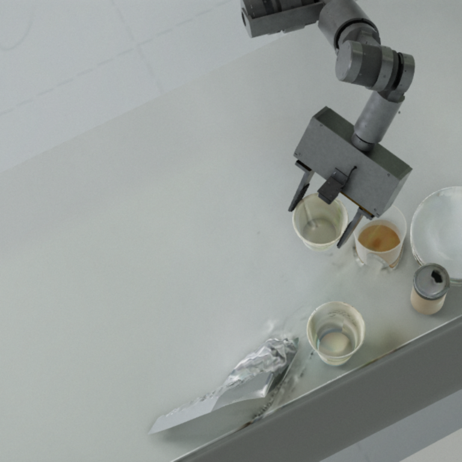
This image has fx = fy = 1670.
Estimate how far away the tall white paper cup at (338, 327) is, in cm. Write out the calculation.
Physical span ≈ 9.3 cm
Opposite edges: (315, 351), (357, 309)
Span in pixels = √((357 − 315)² + (351 − 309)²) = 59 px
Distance = focal length × physical span / span in pixels = 1670 × 9.3 / 59 = 263.2 cm
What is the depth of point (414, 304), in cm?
273.1
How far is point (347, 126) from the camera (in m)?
2.527
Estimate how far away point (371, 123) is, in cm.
246.0
